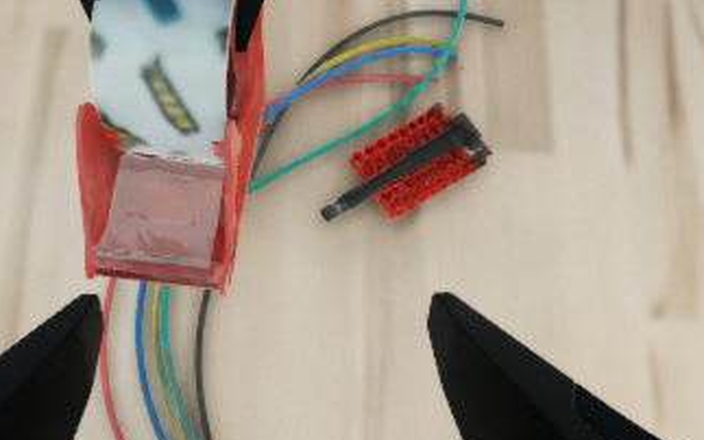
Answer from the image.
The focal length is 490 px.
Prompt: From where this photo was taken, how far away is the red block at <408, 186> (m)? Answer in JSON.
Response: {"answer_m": 0.310}

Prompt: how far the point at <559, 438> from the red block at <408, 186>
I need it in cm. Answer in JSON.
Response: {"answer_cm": 23.5}

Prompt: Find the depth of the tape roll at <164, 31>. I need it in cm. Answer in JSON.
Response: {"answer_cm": 15.6}

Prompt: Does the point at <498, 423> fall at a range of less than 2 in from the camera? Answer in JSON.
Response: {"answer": false}

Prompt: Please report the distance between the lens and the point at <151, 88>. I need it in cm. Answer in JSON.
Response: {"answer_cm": 16.1}

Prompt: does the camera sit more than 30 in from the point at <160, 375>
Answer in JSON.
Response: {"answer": false}

